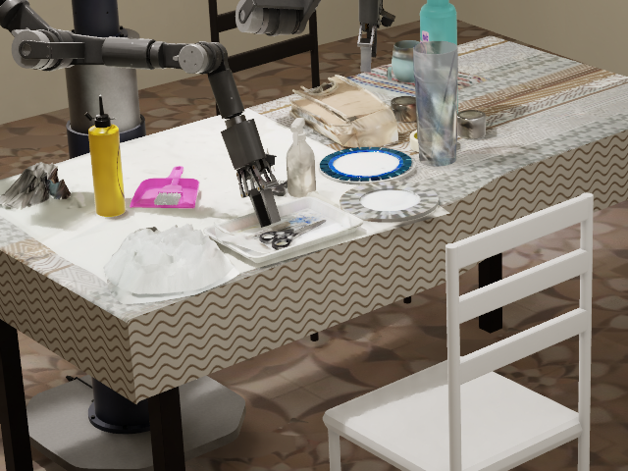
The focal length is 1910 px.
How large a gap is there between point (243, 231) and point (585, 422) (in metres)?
0.758

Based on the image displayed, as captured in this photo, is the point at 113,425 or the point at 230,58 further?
the point at 230,58

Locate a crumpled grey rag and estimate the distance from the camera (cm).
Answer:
[30,183], 395.7 cm

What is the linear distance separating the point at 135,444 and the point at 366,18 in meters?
1.161

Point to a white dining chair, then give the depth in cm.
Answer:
[439,408], 370.1 cm

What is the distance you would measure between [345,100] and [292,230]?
607mm

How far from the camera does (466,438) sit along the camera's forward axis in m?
3.590

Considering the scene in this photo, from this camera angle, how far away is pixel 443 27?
13.643ft

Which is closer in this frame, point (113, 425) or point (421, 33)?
point (421, 33)

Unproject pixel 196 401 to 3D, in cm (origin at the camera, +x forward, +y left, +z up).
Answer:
(466.3, 28.6, -40.6)

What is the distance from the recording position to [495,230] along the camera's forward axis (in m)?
3.329

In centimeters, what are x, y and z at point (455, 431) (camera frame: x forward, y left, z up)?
(340.5, -25.3, -34.9)

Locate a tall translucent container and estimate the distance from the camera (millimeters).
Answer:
[441, 139], 4004 millimeters

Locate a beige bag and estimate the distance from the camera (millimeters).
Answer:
(367,129), 4144 millimeters

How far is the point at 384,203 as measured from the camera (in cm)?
384.4

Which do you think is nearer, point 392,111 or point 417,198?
point 417,198

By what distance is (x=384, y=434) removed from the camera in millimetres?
3618

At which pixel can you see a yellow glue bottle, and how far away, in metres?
(102, 173), 3.818 metres

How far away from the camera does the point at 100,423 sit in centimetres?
455.8

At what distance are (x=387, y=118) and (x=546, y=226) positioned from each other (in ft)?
2.766

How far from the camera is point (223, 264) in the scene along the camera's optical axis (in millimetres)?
3578

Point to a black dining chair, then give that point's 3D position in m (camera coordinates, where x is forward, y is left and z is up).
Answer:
(243, 60), at (5.076, 0.187, 0.466)

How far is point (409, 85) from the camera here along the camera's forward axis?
4513 millimetres
